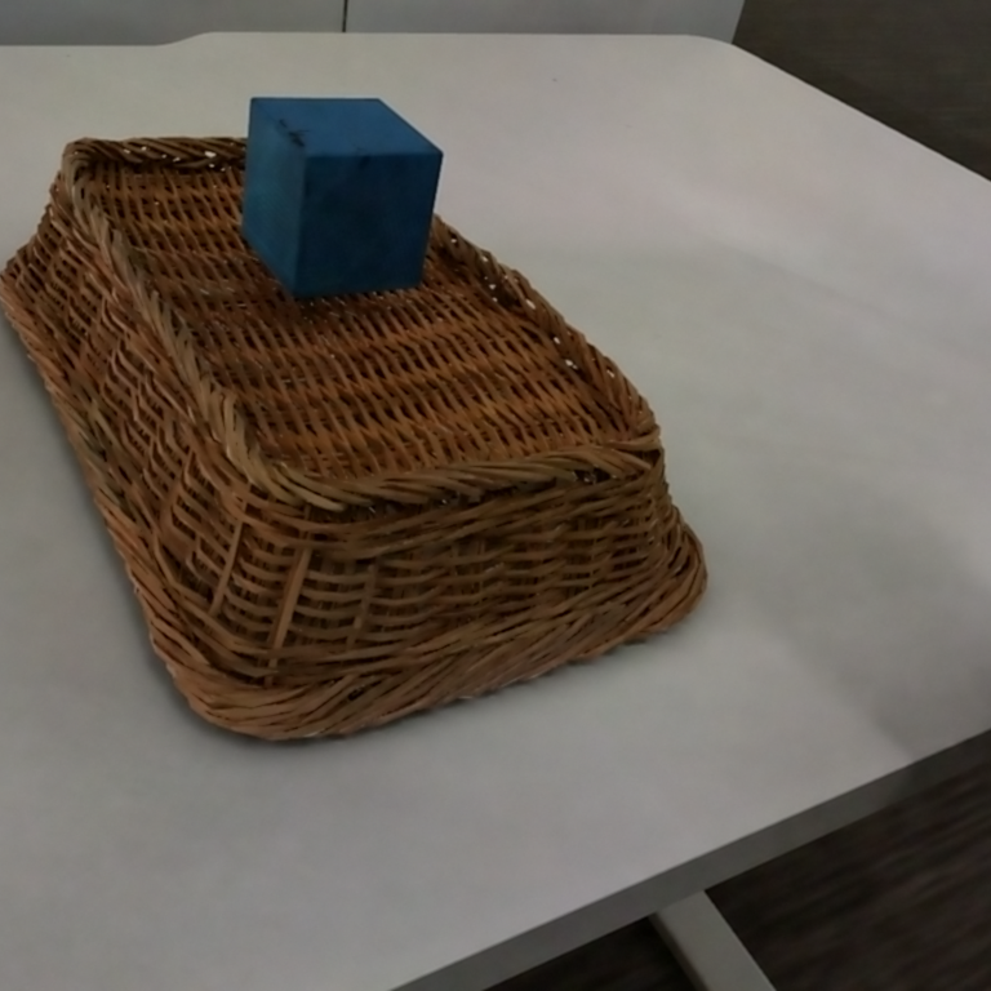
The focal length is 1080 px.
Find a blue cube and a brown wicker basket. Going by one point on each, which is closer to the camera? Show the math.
Blue cube: pixel (365, 201), depth ≈ 35.1 cm
Brown wicker basket: pixel (270, 484), depth ≈ 28.6 cm
Depths: 28.6 < 35.1
Closer: brown wicker basket
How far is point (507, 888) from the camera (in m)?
0.28
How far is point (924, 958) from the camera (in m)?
1.14
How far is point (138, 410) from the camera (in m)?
0.36
